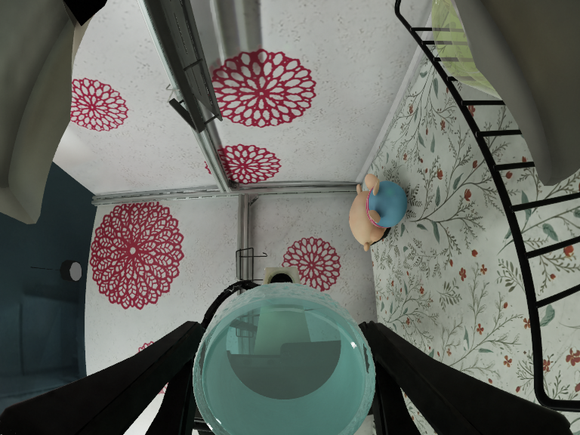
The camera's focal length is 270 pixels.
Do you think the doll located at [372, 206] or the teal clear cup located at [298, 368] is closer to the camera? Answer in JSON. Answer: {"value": "teal clear cup"}
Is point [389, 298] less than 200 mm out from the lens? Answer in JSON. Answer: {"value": false}
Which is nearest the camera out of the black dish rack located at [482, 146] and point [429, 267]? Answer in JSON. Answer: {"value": "black dish rack located at [482, 146]"}
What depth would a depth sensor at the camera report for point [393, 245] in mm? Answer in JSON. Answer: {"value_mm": 557}
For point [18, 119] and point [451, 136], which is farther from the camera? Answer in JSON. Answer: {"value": "point [451, 136]"}
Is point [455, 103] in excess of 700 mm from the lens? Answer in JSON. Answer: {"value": false}
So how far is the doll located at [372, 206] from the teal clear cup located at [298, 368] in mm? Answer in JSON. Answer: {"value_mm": 449}
